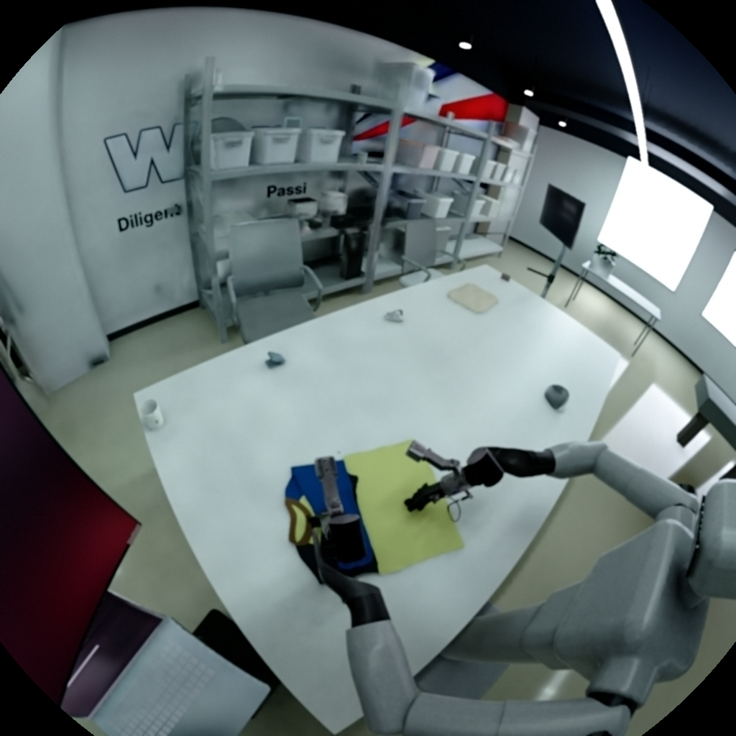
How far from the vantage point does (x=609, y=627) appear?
237 mm

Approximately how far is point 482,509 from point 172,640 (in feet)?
2.805

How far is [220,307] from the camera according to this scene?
2.066 m

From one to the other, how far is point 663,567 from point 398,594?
1.908 feet

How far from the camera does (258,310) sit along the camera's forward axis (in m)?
1.817

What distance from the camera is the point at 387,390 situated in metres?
1.126

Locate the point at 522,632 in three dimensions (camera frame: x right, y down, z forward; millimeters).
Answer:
(345, 589, 467)

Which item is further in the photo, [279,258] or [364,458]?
[279,258]

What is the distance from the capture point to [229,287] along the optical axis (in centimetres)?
161.5

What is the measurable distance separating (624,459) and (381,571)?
650 millimetres

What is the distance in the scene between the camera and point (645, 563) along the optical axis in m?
0.279

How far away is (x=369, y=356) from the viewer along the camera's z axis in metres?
1.249

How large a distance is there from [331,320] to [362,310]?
177mm

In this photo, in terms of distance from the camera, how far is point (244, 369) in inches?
43.15

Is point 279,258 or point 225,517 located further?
point 279,258

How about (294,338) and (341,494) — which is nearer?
(341,494)

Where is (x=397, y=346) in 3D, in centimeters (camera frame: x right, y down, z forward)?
(12.2, -9.2, 132.4)

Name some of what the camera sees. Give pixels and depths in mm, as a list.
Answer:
- chair (265, 266): 1825 mm
